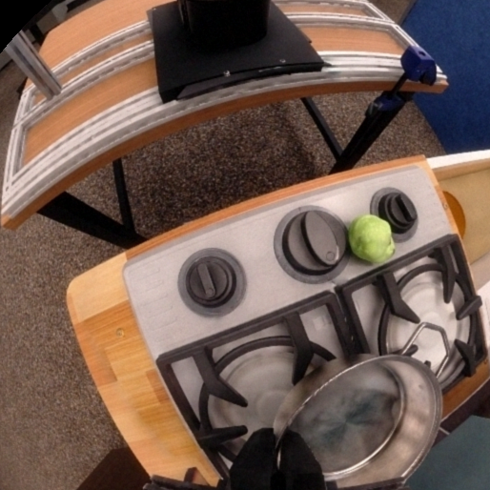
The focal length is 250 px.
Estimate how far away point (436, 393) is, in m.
0.106
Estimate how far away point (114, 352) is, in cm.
16.5
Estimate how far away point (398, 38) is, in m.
0.234
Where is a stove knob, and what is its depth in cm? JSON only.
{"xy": [321, 255], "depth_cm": 15.7}
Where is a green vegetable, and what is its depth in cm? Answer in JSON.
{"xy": [374, 234], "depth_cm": 15.2}
